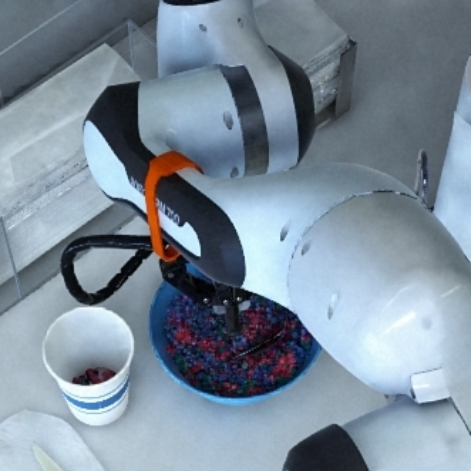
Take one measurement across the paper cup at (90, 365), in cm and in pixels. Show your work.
Real size ≈ 7.9 cm
Edges: (45, 365), (129, 365)
Size in pixels = 129 - 45 = 84 px
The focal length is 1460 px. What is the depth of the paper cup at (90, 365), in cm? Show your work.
Distance = focal length · real size / size in pixels = 1460 · 7.9 / 84 = 137.3 cm
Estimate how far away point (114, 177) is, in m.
1.117
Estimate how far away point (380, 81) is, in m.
1.646
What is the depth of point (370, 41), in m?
1.673
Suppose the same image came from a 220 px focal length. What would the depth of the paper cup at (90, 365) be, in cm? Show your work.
Distance = focal length · real size / size in pixels = 220 · 7.9 / 84 = 20.7 cm
